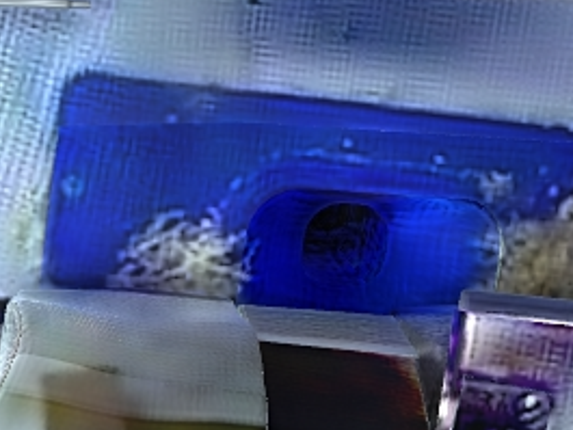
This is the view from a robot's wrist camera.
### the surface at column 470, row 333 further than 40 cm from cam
no

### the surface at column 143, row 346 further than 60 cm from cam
no

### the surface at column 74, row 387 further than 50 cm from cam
no

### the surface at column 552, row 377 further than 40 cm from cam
no

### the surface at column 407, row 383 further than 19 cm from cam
yes

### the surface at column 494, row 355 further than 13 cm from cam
yes

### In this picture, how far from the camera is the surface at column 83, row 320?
33.1 cm

